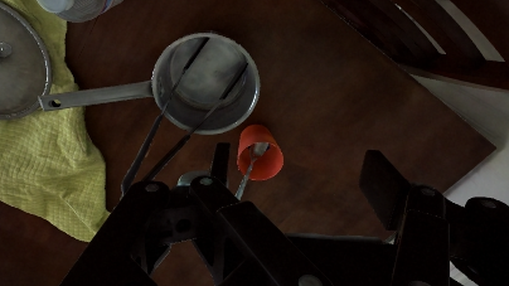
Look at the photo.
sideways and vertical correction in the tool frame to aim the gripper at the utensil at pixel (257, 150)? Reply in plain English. In the end effector's frame, pointing the fingers straight at the utensil at pixel (257, 150) calls for a shift of 0.1 inches right and 6.6 inches down.
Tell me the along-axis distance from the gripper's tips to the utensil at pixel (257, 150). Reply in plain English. About 14.4 inches.
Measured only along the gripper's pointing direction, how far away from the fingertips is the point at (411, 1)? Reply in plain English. Still 13.8 inches.
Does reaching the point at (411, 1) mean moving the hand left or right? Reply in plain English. Hmm, right.
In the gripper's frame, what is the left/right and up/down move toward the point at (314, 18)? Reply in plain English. 3.5 inches right and 1.8 inches up should do it.
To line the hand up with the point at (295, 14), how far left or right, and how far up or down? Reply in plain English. 2.3 inches right and 2.0 inches up, roughly.
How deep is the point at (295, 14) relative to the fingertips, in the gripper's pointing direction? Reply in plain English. It's 15.5 inches.
